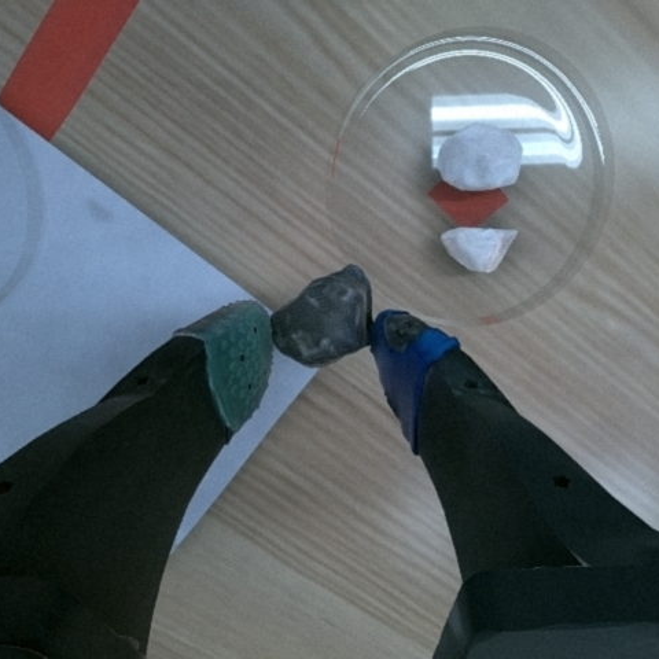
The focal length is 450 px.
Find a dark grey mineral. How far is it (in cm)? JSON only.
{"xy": [328, 332], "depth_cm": 10.8}
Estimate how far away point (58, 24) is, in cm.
14.1
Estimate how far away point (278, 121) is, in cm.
15.2
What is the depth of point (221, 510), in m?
0.18
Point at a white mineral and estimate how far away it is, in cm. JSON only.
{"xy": [477, 162], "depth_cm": 13.7}
